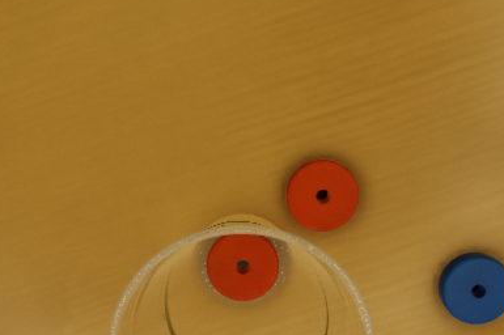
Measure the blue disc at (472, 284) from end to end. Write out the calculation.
Actual size ≈ 3.8 cm
Edge pixels: (449, 261), (501, 313)
Apparent size = √((501 − 449)² + (313 − 261)²) = 74 px
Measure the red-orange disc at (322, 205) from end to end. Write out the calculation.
Actual size ≈ 3.8 cm
Edge pixels: (322, 158), (322, 231)
Apparent size = 231 − 158 = 73 px
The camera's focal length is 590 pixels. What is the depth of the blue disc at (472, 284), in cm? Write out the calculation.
Distance = focal length × actual size / apparent size = 590 × 3.8 / 74 = 30.3 cm
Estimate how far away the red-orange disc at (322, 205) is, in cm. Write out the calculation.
Distance = focal length × actual size / apparent size = 590 × 3.8 / 73 = 30.7 cm
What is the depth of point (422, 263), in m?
0.319
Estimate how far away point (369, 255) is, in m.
0.318
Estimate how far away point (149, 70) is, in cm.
30.5
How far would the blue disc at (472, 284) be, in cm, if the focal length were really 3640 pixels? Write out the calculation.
Distance = focal length × actual size / apparent size = 3640 × 3.8 / 74 = 186.9 cm
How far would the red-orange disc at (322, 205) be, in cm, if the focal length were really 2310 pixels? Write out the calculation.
Distance = focal length × actual size / apparent size = 2310 × 3.8 / 73 = 120.2 cm
